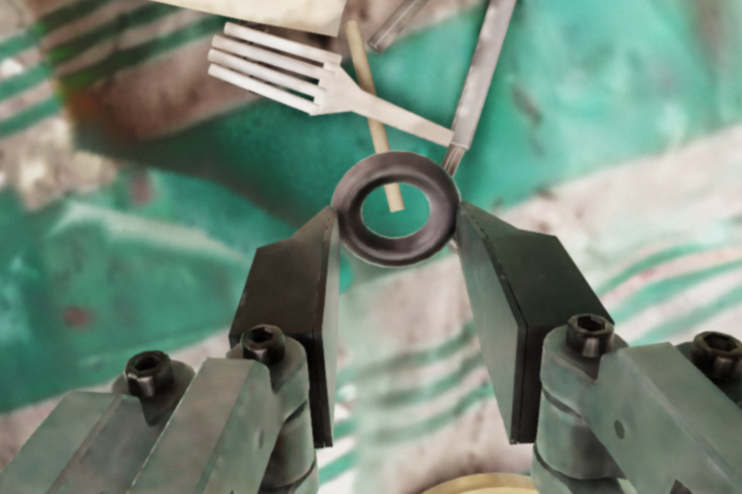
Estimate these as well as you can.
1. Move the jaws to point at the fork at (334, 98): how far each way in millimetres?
left: 17 millimeters, up: 5 millimeters
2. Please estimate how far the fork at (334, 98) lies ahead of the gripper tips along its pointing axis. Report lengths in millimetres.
91 millimeters
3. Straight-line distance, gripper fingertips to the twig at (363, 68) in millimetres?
104 millimeters
